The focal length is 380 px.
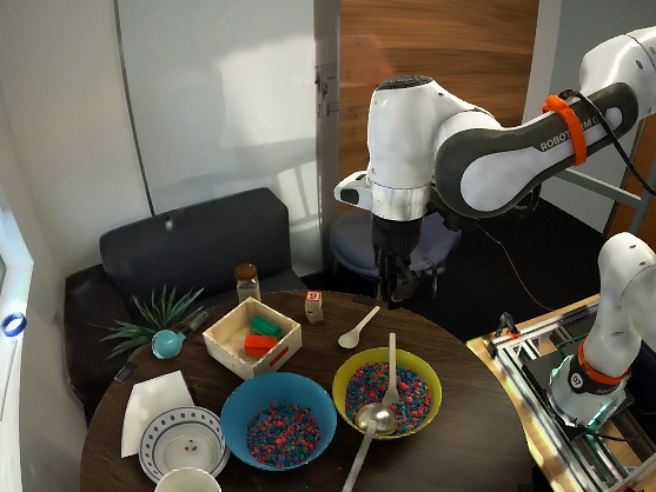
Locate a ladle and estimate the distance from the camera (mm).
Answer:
(377, 419), 519 mm

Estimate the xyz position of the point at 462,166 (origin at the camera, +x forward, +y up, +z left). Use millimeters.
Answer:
(353, 77, -131)

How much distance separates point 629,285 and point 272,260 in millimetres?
1645

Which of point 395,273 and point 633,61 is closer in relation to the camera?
point 633,61

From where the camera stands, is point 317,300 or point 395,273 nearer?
point 395,273

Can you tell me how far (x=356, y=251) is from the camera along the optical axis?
2039 mm

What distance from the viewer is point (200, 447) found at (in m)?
0.543

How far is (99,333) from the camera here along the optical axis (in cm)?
131.3

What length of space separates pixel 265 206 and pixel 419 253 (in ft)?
2.779

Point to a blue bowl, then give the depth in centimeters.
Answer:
(293, 393), 60.7 centimeters

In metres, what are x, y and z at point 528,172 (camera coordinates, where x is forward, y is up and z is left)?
(0.347, 0.073, -0.202)

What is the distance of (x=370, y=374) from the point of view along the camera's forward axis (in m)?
0.629

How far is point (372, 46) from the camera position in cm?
190.2

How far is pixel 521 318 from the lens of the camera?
2.168m

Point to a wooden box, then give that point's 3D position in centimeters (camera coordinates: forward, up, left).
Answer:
[236, 323], at (74.6, -15.5, 18.4)

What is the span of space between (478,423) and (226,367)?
18.42 inches

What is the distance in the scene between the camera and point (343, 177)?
2279mm

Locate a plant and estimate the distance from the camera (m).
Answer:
(139,340), 1.282 m

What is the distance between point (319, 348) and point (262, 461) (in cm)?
26.2

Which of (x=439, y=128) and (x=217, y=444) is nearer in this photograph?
(x=439, y=128)

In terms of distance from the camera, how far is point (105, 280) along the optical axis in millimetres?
1574
